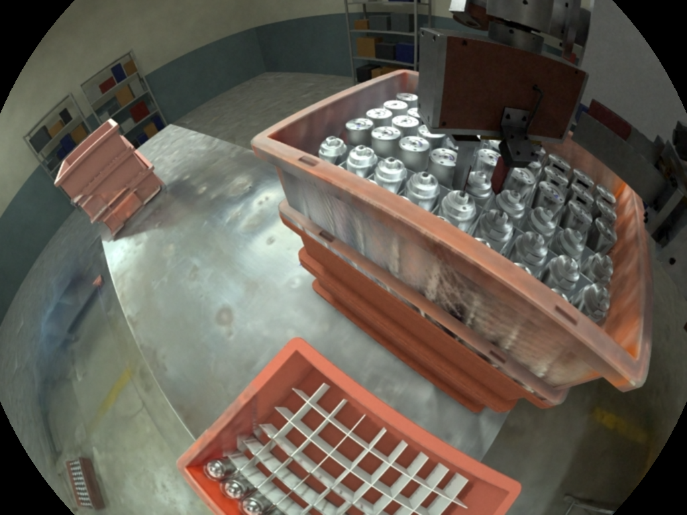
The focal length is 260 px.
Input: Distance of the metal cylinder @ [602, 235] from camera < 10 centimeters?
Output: no
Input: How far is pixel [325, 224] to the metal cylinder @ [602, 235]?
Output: 34.0 centimeters
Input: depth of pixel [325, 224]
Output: 30.8 centimeters
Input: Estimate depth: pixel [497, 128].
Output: 17.1 centimeters
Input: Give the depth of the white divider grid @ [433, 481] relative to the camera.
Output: 29.4 centimeters
